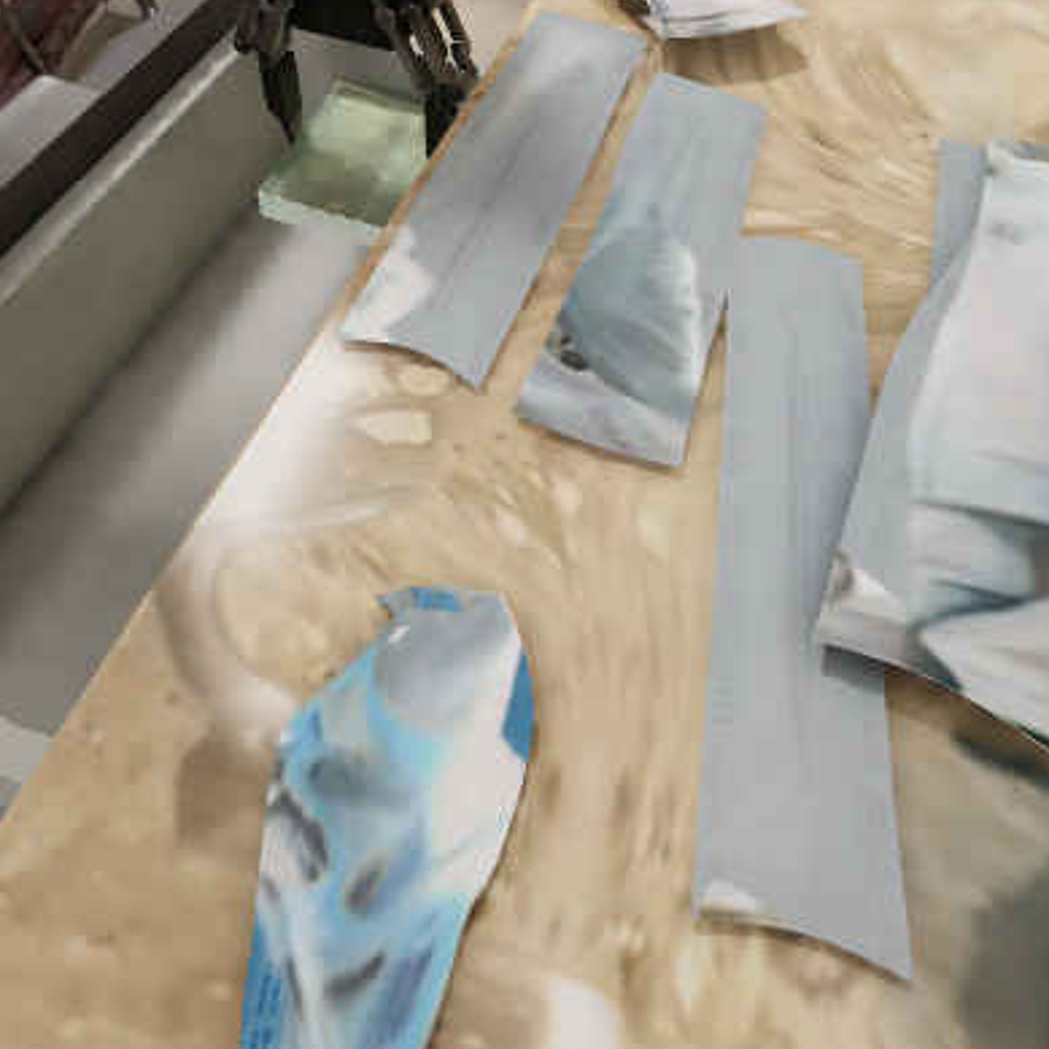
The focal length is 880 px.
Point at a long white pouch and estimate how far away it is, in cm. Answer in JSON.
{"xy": [985, 519], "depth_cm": 26.9}
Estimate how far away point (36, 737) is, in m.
0.298
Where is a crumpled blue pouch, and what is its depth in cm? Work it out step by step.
Position in the image: (373, 961)
Endpoints: (264, 835), (493, 868)
Apparent span = √((493 - 264)² + (868 - 835)²) = 231 px
Real span ≈ 5.5 cm
Depth = focal length × real span / apparent span = 880 × 5.5 / 231 = 21.0 cm
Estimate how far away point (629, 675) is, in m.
0.243
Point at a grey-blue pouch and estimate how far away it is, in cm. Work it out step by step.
Position in the image: (559, 114)
Endpoints: (439, 162), (560, 226)
Apparent span = √((560 - 439)² + (226 - 162)²) = 137 px
Real span ≈ 5.6 cm
Depth = focal length × real span / apparent span = 880 × 5.6 / 137 = 36.0 cm
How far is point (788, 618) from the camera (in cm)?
25.4
